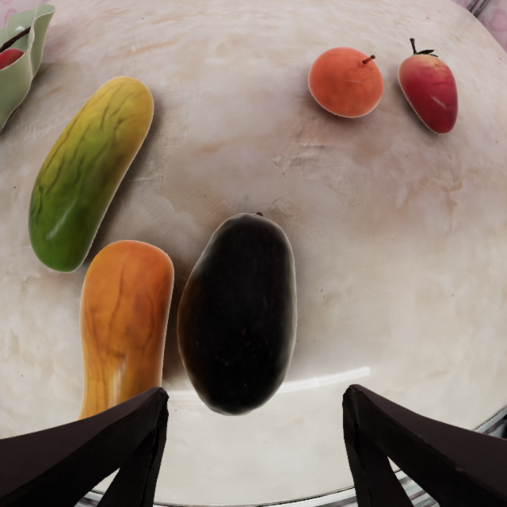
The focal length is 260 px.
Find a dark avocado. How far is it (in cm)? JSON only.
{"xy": [254, 326], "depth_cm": 8.2}
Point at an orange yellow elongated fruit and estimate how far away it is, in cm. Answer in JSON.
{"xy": [142, 298], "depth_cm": 9.3}
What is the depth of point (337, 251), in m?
0.136
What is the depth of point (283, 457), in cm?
11.6
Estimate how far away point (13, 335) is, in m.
0.119
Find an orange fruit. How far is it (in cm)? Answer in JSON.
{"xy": [333, 75], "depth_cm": 11.8}
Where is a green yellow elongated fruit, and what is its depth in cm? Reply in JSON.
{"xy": [87, 190], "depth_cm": 10.5}
